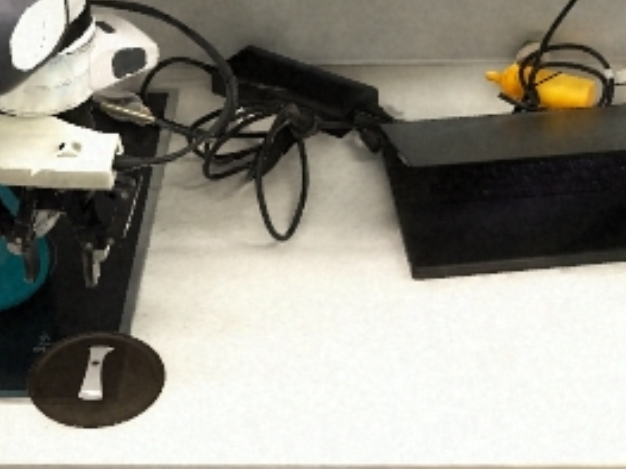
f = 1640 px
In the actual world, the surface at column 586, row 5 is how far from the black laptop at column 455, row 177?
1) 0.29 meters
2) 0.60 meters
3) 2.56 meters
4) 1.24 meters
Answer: 1
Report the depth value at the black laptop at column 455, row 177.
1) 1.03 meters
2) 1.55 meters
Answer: 2
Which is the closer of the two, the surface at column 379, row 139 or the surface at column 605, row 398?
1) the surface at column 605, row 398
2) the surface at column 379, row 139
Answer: 1
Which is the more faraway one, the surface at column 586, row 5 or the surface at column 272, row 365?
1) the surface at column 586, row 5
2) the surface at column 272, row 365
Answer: 1
